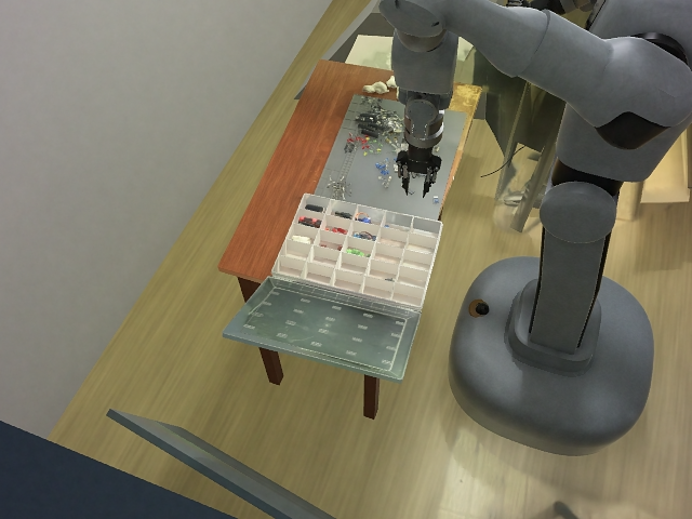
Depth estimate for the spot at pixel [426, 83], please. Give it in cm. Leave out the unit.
100
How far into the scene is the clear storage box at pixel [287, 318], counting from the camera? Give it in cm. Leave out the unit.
119
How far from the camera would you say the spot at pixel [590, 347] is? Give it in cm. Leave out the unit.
167
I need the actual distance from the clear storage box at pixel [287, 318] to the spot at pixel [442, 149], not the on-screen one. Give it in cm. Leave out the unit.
64
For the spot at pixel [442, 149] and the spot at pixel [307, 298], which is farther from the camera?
spot at pixel [442, 149]
